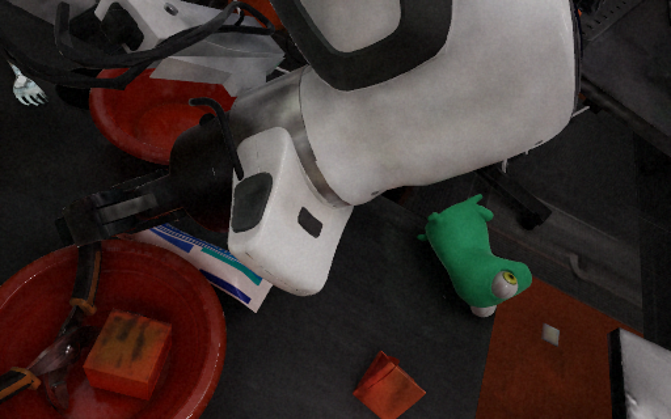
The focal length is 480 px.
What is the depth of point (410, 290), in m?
0.511
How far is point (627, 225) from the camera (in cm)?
185.8
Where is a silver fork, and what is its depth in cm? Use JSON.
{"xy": [20, 87], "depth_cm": 52.2}
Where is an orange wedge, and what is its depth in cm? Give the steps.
Position in the image: (383, 390)
Edges: (367, 369), (409, 407)
Size in the image = sqrt((409 - 367)^2 + (407 - 369)^2) = 57 px
Real size ≈ 4.9 cm
Distance = focal length * real size / size in the image = 480 * 4.9 / 57 = 41.3 cm
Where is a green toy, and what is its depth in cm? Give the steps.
Position in the image: (501, 278)
Edges: (444, 209), (508, 299)
Size in the image = sqrt((508 - 444)^2 + (299 - 209)^2) = 110 px
Real size ≈ 11.4 cm
Distance = focal length * real size / size in the image = 480 * 11.4 / 110 = 49.7 cm
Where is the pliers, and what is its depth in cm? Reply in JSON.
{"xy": [77, 335], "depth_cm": 36.0}
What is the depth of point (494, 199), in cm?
173.5
